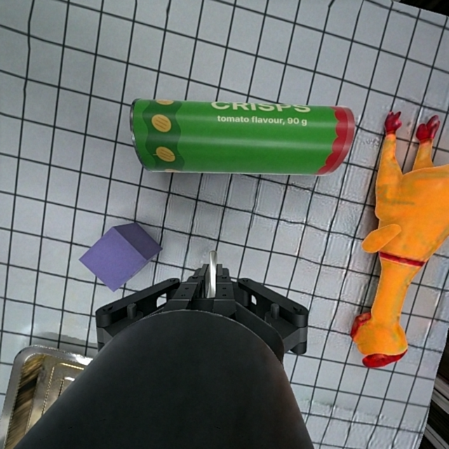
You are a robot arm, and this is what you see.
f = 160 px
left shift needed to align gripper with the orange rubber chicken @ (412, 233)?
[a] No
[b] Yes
a
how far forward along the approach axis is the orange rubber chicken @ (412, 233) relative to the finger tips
0.3in.
